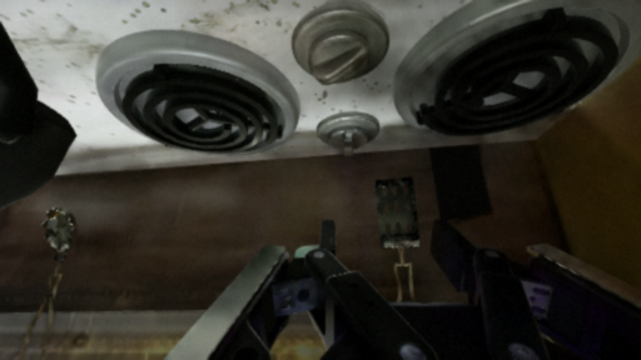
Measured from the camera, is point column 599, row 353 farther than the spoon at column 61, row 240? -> Nope
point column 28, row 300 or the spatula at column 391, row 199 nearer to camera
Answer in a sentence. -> Between point column 28, row 300 and the spatula at column 391, row 199, the one more in the foreground is the spatula at column 391, row 199.
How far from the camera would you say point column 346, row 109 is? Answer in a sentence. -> Looking through the camera, point column 346, row 109 is about 223 mm away.
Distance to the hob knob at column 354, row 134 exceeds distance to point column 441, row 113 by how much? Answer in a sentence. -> Compared with point column 441, row 113, the hob knob at column 354, row 134 is farther from the lens by 39 mm.
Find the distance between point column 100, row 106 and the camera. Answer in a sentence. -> Relative to the camera, point column 100, row 106 sits at a depth of 214 mm.
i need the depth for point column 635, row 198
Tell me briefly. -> Point column 635, row 198 sits 182 mm from the camera.
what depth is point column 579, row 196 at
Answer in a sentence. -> From the viewpoint of this photo, point column 579, row 196 is 228 mm away.
